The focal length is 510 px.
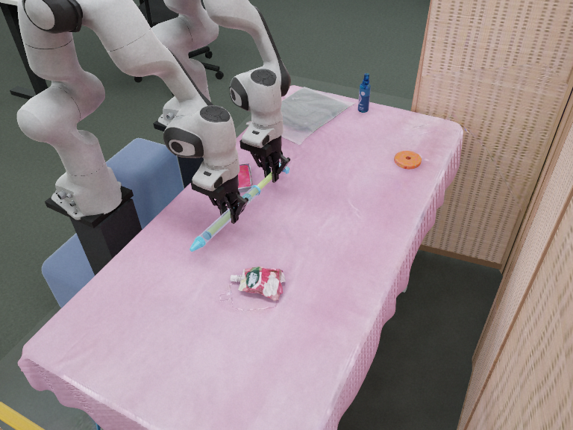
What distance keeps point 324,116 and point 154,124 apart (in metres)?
0.63

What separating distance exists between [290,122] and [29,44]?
92.4 cm

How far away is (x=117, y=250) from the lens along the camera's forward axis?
1612 millimetres

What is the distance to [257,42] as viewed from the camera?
56.78 inches

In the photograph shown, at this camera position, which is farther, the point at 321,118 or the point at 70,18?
the point at 321,118

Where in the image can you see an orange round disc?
(401,157)

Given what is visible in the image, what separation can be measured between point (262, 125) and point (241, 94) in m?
0.10

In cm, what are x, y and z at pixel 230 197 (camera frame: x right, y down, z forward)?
(-15.0, -4.7, 136.2)

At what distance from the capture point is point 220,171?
1269 millimetres

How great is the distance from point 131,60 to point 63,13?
15.6cm

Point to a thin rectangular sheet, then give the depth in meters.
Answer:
(310, 104), 1.949 meters

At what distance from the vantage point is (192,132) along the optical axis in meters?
1.22

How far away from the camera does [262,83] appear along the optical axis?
52.39 inches

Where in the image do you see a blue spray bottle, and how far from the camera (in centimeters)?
[365,95], 187.3 centimeters

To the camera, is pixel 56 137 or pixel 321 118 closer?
pixel 56 137

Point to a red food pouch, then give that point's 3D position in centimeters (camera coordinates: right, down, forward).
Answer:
(251, 284), at (-9.0, 17.5, 129.3)

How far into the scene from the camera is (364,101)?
188.9 centimetres

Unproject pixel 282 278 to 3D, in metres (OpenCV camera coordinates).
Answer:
(-0.011, 0.163, 1.315)

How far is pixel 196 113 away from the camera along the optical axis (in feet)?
3.99

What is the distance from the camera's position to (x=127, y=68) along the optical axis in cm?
112.6

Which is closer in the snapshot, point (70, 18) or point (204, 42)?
point (70, 18)
